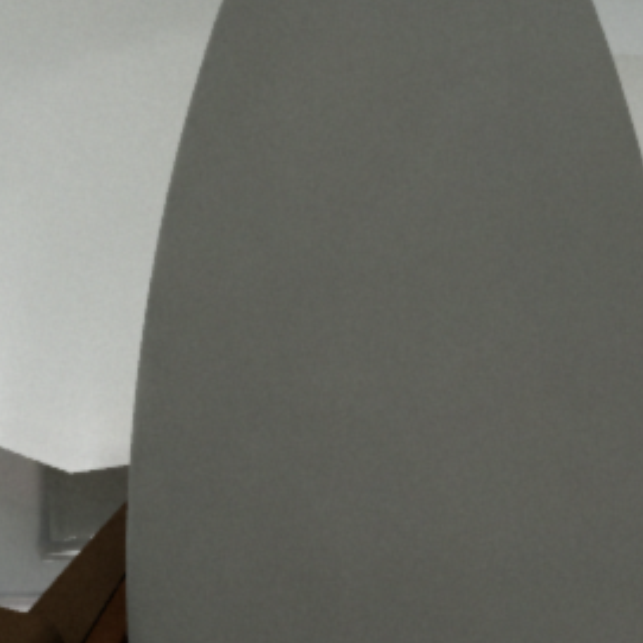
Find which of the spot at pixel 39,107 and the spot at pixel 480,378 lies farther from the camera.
The spot at pixel 39,107
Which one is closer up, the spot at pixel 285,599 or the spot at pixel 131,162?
The spot at pixel 285,599
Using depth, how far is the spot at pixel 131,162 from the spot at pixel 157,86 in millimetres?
42 mm
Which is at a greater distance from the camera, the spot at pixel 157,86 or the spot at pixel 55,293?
The spot at pixel 55,293
